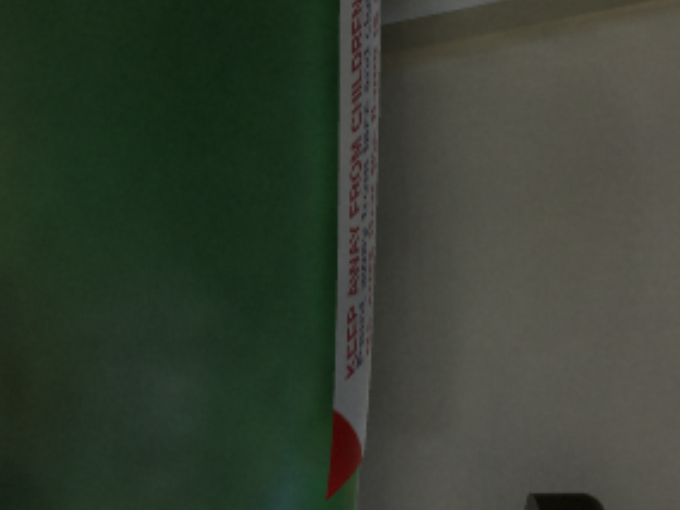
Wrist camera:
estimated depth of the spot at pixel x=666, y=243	17.1 cm
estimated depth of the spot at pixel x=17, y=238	13.9 cm
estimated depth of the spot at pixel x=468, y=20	16.2 cm
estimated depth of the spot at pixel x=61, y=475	14.7 cm
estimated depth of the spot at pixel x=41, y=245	14.0 cm
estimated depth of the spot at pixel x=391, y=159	16.6 cm
